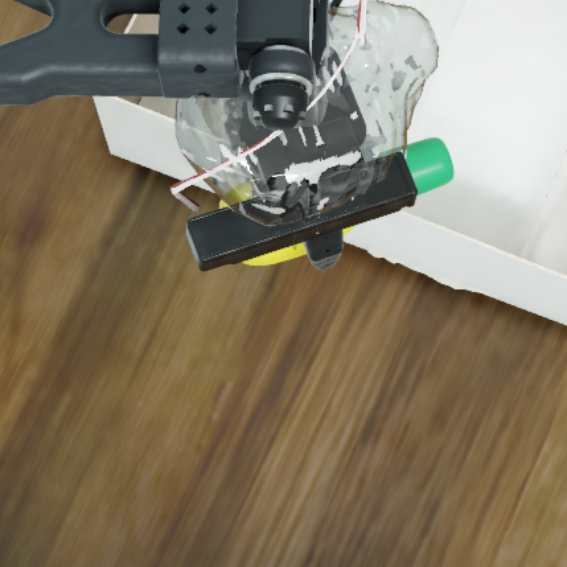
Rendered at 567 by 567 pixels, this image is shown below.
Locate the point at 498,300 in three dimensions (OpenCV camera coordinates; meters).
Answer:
(0.096, 0.008, 1.263)

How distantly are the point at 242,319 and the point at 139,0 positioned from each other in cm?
25.5

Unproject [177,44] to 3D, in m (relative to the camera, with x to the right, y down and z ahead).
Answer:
(-0.038, -0.086, 1.019)

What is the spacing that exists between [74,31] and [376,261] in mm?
281

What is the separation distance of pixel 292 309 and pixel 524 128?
0.441 feet

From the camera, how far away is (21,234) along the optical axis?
4.231ft

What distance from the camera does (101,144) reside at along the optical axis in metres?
1.304

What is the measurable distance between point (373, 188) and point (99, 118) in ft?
0.786

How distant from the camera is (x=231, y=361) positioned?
1261 mm

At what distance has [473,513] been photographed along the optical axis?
4.029 feet

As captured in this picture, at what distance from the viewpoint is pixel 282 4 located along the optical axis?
1.026 m

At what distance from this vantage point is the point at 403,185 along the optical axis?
3.478 ft

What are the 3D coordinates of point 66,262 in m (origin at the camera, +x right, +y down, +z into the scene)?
(-0.098, -0.010, 1.283)

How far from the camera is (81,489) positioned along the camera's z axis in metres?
1.243

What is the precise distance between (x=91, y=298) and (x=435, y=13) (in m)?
0.207

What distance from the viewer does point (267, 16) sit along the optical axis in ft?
3.362

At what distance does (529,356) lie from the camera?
1.253 m

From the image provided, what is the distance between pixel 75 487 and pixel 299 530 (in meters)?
0.100
